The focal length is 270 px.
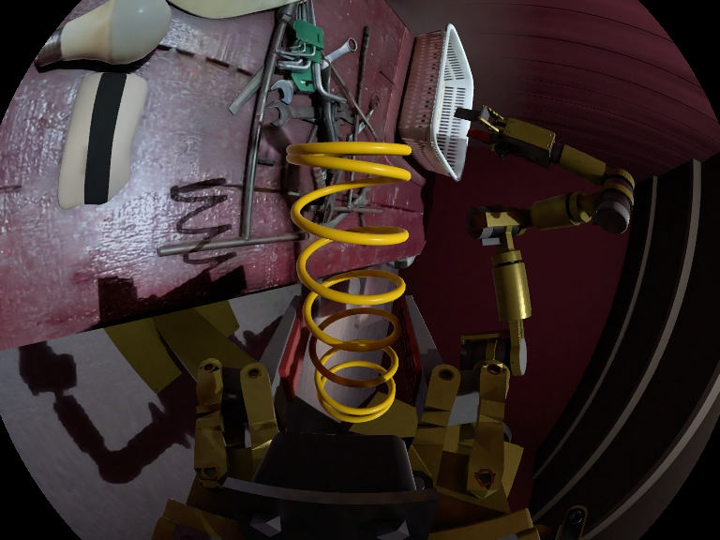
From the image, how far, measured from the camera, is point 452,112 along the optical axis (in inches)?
23.49

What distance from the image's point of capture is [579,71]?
656 millimetres

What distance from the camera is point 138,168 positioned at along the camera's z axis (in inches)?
5.84

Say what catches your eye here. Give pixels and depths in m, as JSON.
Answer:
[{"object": "yellow coil spring", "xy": [322, 151], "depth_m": 0.082}, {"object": "white plastic basket", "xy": [445, 82], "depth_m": 0.591}, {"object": "wrench", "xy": [312, 112], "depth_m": 0.279}]

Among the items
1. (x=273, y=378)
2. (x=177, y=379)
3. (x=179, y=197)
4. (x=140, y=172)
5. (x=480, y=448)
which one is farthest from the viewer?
(x=177, y=379)

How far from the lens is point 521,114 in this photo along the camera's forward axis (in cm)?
136.2

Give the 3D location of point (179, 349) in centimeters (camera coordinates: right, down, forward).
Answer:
(-48.1, 21.1, 57.9)

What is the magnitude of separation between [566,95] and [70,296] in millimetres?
1797

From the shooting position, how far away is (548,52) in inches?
25.15

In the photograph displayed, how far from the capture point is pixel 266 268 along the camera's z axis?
0.296m

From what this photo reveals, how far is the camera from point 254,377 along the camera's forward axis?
0.281 feet

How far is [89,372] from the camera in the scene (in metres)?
0.689

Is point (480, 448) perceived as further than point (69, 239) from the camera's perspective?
No

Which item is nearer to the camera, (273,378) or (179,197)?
(273,378)

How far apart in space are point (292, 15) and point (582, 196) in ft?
1.757

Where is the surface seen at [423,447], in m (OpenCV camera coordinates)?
(0.018, 0.050, 0.063)

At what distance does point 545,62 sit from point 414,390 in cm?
139.6

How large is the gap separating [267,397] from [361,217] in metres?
0.369
